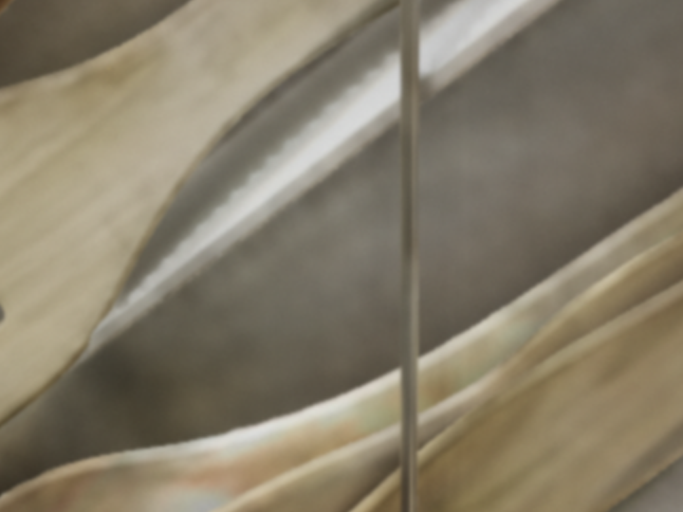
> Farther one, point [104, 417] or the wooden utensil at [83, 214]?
point [104, 417]
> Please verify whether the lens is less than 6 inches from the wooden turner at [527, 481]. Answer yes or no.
no
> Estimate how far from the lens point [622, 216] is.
about 10.8 inches
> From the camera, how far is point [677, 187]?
about 10.5 inches
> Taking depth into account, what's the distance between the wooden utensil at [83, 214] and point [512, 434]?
about 3.4 inches
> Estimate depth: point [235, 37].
about 9.5 inches
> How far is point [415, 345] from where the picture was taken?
about 9.2 inches
